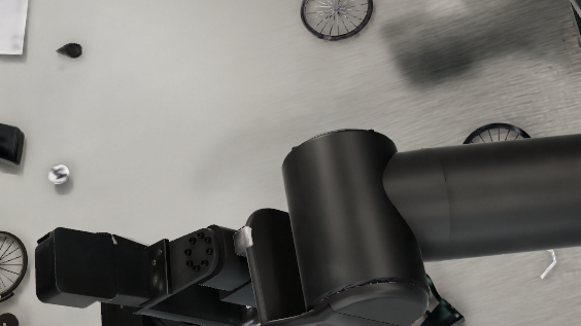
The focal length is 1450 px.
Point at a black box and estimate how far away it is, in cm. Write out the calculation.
Position in the image: (5, 138)
Endpoints: (0, 160), (8, 124)
Apparent span = √((8 - 0)² + (160 - 124)²) = 37 px
Physical span ≈ 3.5 cm
Distance from the camera = focal length × physical span / apparent span = 1450 × 3.5 / 37 = 137.2 cm
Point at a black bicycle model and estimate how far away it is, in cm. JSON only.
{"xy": [7, 319], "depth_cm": 127.7}
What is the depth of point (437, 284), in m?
1.218
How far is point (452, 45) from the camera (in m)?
1.301
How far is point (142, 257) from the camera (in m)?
0.991
